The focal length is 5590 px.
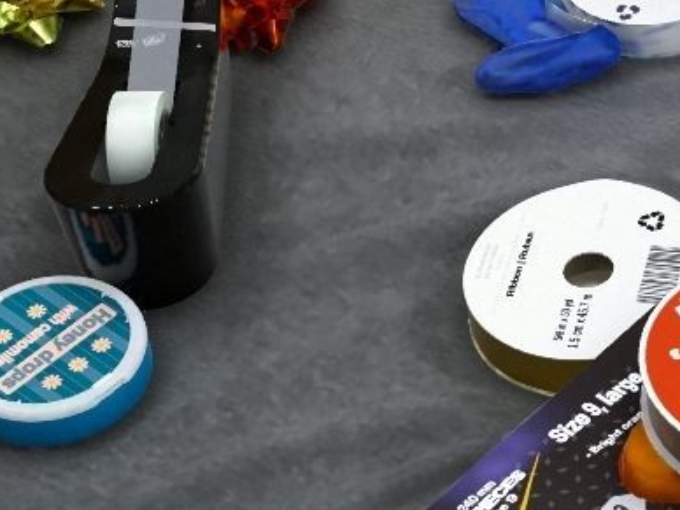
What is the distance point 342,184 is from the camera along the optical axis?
227.8 cm

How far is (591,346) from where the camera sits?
2159 mm

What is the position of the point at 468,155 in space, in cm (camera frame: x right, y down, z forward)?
(5.3, -4.1, 228.0)

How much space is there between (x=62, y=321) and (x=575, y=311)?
0.674 feet

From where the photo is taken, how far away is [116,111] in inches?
87.79

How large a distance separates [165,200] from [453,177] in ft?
0.461

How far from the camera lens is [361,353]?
2205 mm

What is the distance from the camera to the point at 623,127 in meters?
2.277

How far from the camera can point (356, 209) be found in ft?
7.432

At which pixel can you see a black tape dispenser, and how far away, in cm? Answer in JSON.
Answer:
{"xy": [137, 232], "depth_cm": 219.7}

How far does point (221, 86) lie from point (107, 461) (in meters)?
0.185

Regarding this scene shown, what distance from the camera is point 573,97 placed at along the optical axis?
2.294 m

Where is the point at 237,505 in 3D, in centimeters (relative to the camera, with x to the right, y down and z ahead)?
(-4.0, 9.7, 215.7)

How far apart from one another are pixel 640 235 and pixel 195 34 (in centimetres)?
21.3

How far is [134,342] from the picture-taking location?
2198 mm
